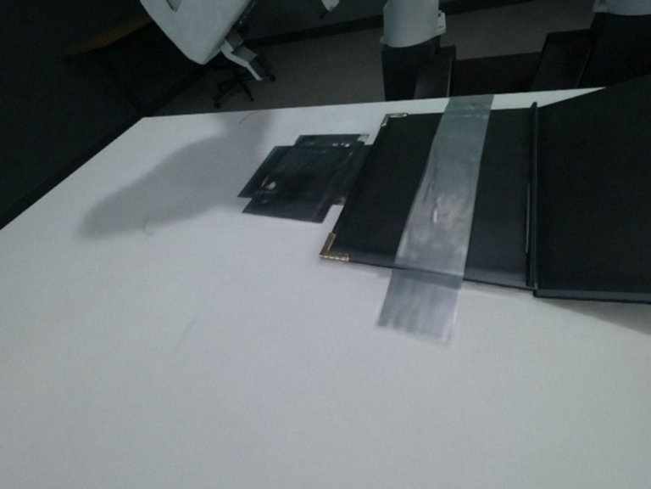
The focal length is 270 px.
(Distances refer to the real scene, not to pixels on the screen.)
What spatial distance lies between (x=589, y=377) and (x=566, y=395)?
0.017 metres

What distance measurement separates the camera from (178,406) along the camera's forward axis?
198mm

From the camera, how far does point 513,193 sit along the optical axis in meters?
0.232

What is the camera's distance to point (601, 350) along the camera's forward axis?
0.156m

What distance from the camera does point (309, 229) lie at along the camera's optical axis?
0.895ft

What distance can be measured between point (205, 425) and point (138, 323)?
0.126 metres

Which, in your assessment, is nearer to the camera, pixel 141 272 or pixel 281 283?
pixel 281 283

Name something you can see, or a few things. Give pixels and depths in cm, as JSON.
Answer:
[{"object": "black rectangular cover", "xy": [504, 184], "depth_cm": 24.0}]

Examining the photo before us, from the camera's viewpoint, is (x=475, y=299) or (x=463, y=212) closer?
(x=475, y=299)

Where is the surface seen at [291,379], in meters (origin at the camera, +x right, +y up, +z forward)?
(-0.024, -0.093, 0.189)

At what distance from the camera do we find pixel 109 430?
0.200 metres

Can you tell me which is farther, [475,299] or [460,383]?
[475,299]

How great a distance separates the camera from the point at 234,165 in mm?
386

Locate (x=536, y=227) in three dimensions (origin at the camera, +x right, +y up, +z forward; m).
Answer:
(0.160, 0.013, 0.208)

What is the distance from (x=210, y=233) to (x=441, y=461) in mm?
282

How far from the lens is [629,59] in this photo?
24.37 inches

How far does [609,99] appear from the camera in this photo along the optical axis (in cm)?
24.8

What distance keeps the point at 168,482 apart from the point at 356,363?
0.137m
